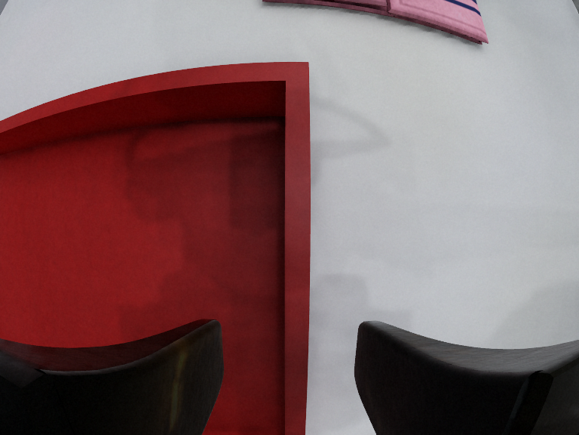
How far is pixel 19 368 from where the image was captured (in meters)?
0.015

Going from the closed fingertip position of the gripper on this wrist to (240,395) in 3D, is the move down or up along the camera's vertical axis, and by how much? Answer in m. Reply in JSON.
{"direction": "down", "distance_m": 0.049}

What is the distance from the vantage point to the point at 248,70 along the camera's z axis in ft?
0.282

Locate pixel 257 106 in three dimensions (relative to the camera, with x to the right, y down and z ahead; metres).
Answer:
(-0.013, -0.046, 0.108)

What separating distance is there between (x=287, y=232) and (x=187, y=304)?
0.230ft

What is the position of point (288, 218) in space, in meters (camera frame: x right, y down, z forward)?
(0.000, 0.000, 0.086)

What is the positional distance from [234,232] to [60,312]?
0.416 feet

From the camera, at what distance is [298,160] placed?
0.281 feet

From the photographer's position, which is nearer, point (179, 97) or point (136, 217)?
point (179, 97)

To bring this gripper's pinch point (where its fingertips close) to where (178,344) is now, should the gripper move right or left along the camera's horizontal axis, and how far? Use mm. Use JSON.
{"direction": "left", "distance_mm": 24}

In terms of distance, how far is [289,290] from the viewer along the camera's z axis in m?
0.086

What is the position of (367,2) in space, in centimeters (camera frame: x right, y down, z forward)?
(4.3, -11.7, 11.6)

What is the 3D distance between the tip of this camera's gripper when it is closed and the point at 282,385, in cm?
5.6

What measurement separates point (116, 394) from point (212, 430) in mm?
137

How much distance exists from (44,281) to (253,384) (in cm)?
14.3

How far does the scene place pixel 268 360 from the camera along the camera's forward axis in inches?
4.75

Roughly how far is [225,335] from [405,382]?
0.310 ft

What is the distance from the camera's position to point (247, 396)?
0.121 m

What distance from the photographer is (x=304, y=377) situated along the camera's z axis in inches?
3.37

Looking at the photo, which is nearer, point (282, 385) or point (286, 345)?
point (286, 345)

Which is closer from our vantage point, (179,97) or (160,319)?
(179,97)

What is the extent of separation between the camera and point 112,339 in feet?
0.399

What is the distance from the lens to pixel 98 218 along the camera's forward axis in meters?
0.122

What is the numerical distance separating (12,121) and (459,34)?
0.260m

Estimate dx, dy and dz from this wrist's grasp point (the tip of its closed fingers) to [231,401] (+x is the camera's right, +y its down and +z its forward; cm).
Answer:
(-3.0, 5.4, 3.8)
